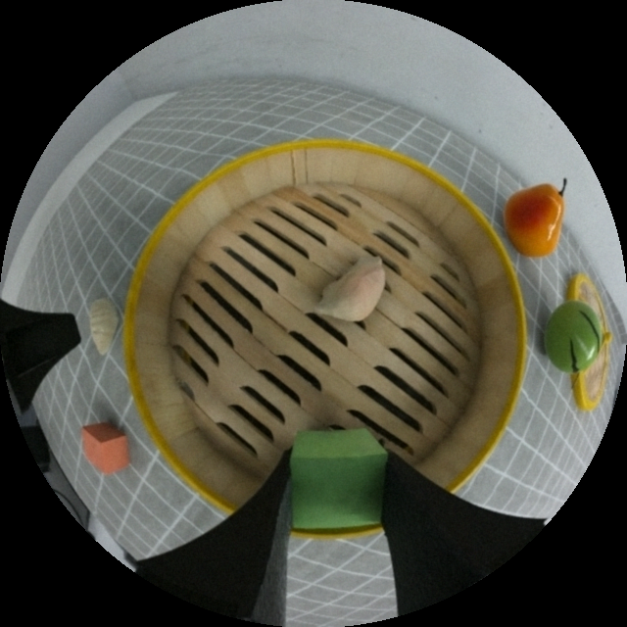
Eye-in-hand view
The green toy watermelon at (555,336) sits 11.0 centimetres from the camera.
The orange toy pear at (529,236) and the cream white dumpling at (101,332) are 41.3 centimetres apart.
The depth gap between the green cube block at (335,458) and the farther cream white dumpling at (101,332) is 6.5 centimetres.
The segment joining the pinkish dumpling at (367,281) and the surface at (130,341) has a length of 12.1 centimetres.
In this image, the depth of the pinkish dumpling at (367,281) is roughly 10.3 centimetres.
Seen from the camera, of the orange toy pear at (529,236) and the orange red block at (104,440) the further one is the orange toy pear.
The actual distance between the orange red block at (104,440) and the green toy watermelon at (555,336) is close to 40.9 centimetres.
